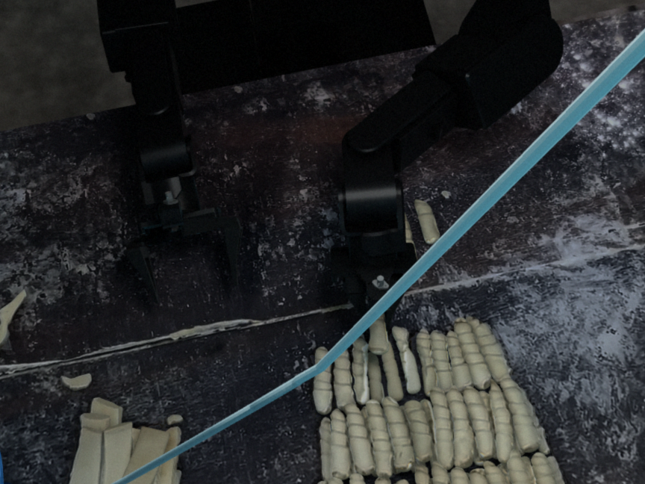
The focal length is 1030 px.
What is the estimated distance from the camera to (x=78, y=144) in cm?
148.0

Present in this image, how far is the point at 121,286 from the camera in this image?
139.8cm

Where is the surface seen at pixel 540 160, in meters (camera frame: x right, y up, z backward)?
(0.306, 0.115, -1.445)

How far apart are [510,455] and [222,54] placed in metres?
1.194

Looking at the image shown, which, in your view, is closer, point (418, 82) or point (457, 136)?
point (418, 82)

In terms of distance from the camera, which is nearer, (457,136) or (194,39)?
(457,136)

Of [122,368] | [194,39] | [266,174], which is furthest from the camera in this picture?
[194,39]

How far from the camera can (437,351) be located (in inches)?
52.47

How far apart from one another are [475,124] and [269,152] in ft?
1.095

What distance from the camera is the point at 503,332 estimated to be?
1.355 metres

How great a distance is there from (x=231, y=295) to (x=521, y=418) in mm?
412

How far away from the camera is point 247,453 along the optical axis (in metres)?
1.310

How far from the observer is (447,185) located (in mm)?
1436

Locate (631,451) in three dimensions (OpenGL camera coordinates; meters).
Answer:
(0.388, -0.263, -1.292)

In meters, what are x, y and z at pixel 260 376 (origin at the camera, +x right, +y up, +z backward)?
(-0.081, -0.175, -1.345)

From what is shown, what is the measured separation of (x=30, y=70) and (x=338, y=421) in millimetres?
1507

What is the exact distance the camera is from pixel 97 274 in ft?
4.613

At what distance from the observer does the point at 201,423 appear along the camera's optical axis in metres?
1.326

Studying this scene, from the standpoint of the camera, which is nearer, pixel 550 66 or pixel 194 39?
pixel 550 66

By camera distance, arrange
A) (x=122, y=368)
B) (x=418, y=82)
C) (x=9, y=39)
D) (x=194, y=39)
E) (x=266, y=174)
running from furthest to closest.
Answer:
(x=9, y=39) > (x=194, y=39) > (x=266, y=174) > (x=122, y=368) > (x=418, y=82)

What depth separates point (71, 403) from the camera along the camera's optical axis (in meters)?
1.342

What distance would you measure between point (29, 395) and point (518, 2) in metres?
0.798

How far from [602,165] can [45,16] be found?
1.571m
